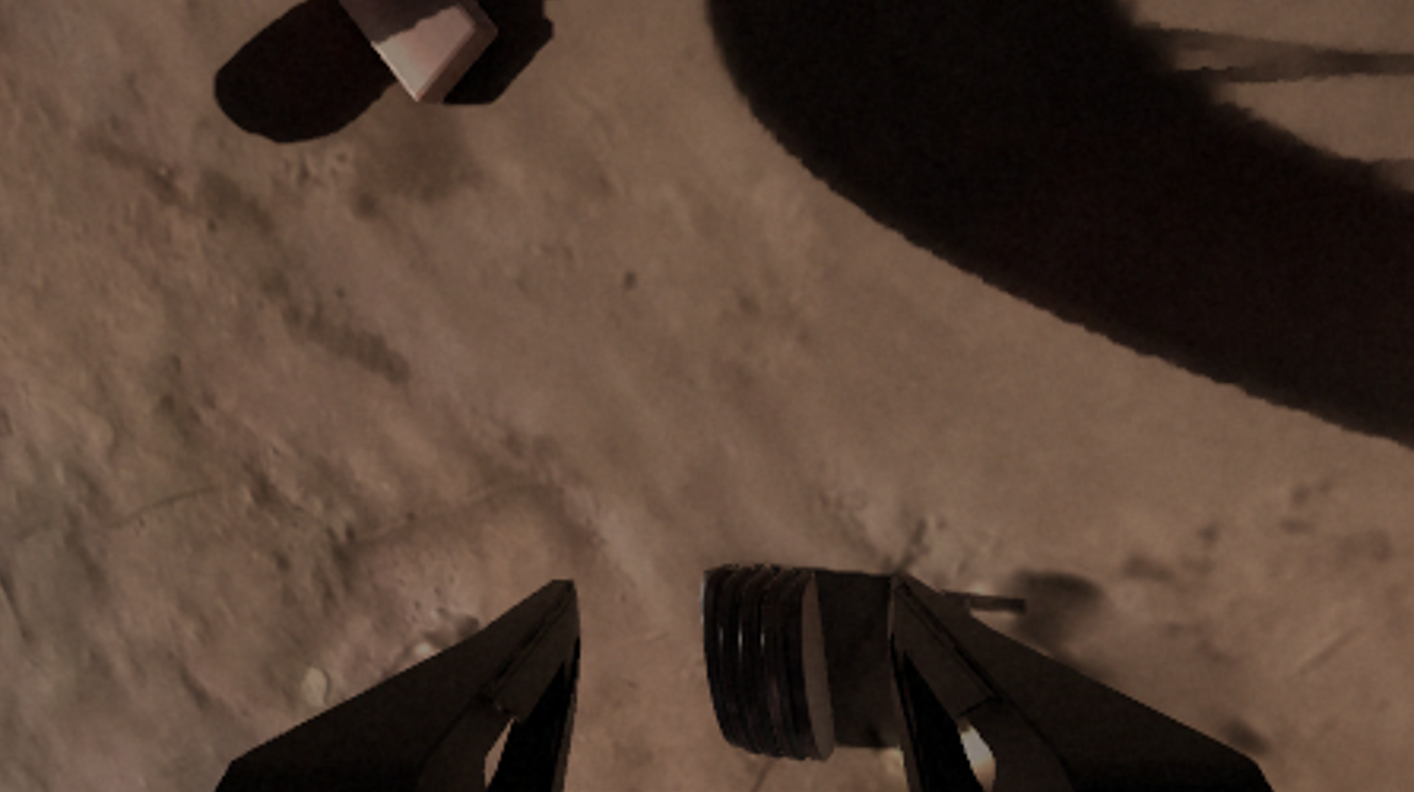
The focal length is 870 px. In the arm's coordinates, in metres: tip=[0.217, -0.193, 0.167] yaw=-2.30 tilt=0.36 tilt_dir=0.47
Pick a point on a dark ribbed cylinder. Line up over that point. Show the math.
Dark ribbed cylinder: pixel (752, 654)
Where the gripper would land: (872, 412)
Error right in the image ≈ -0.030 m
Error up in the image ≈ -0.076 m
Image right, in the arm's axes = (cos(yaw), sin(yaw)) = (cos(-2.30), sin(-2.30)) = (-0.666, -0.746)
Image up, in the arm's axes = (-sin(yaw), cos(yaw)) = (0.746, -0.666)
Move = error right × image right + error up × image up = -0.030 × (-0.666, -0.746) + (-0.076) × (0.746, -0.666) = (-0.037, 0.073) m
New position = tip + move = (0.217, -0.193) + (-0.037, 0.073) = (0.180, -0.120) m
Distance to move = √((-0.037)² + 0.073²) = 0.082 m
Lined up before the move (within 0.02 m)? 0.082 ≥ 0.02, so no
